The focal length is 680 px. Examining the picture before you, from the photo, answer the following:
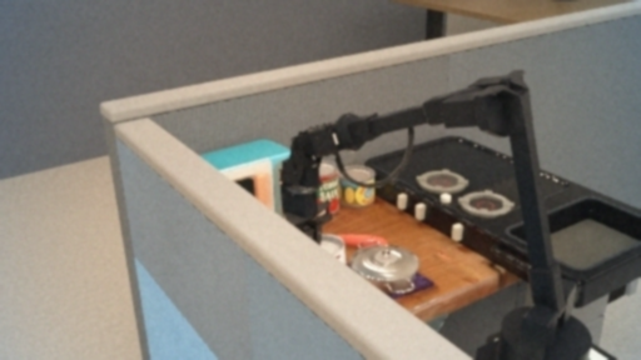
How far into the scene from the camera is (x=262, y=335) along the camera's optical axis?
0.75 m

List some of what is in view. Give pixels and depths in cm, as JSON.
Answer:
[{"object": "silver lid", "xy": [398, 260], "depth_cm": 100.0}]

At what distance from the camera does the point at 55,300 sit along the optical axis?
2297 mm

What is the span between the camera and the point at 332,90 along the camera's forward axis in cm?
127.6

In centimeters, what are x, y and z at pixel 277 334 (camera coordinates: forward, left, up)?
(71.5, 4.6, -16.4)

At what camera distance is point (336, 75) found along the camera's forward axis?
49.87 inches

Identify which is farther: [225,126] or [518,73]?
[225,126]

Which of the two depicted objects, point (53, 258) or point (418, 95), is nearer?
point (418, 95)

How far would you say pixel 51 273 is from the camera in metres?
2.46

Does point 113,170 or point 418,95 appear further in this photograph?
point 418,95

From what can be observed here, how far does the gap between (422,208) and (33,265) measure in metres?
1.84

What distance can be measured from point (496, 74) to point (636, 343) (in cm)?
105.0

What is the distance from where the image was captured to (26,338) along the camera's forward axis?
6.933 feet

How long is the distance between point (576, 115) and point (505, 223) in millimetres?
775

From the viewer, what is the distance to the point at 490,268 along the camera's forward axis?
105.6cm

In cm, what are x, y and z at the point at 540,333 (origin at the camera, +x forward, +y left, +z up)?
(73.7, -24.0, -16.7)

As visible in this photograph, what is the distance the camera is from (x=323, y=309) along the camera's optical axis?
0.61 m

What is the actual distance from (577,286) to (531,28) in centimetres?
77.7
